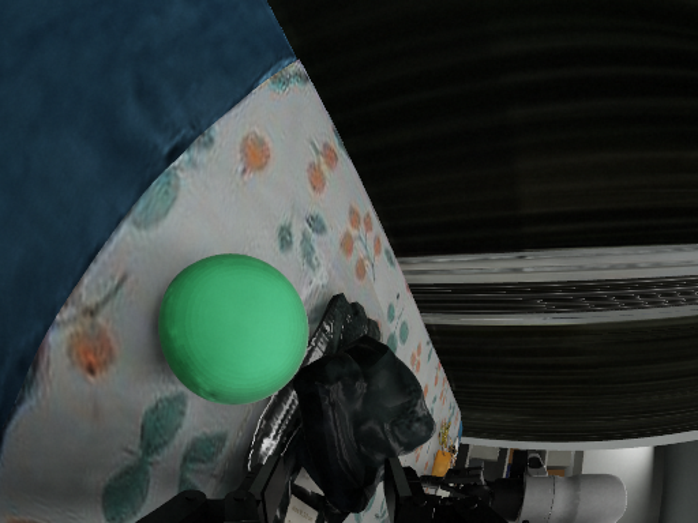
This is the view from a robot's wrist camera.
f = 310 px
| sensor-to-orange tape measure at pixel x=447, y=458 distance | 51 cm |
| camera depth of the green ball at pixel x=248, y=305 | 10 cm |
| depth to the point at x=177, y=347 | 9 cm |
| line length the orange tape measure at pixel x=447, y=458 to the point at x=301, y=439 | 50 cm |
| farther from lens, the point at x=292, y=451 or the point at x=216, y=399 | the point at x=292, y=451 |
